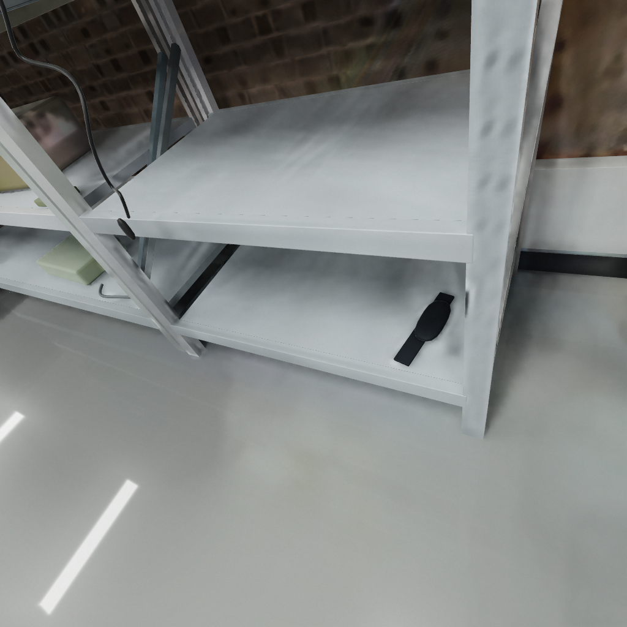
Is the black strap at pixel (436,320) more distant from the camera than 60 centimetres?
Options: Yes | No
-> Yes
If I'm looking through this camera, how far away is point (121,300)?
Options: 139 centimetres | 30 centimetres | 14 centimetres | 64 centimetres
-> 139 centimetres
Note to self: check how much farther point (521,330) is from the camera than point (148,213).
Options: 17 centimetres | 24 centimetres
-> 24 centimetres
Can you tell if the black cable at pixel (2,5) is more than 90 centimetres away from the camera?
Options: No | Yes
-> No
Need depth of point (410,273) from the camera.
Options: 106 centimetres | 228 centimetres | 493 centimetres
-> 106 centimetres
camera to point (389,89) distance pls
Options: 90 centimetres | 140 centimetres
-> 90 centimetres
I need to know which is nearer the camera, point (470,365) or point (243,32).
Options: point (470,365) | point (243,32)
-> point (470,365)
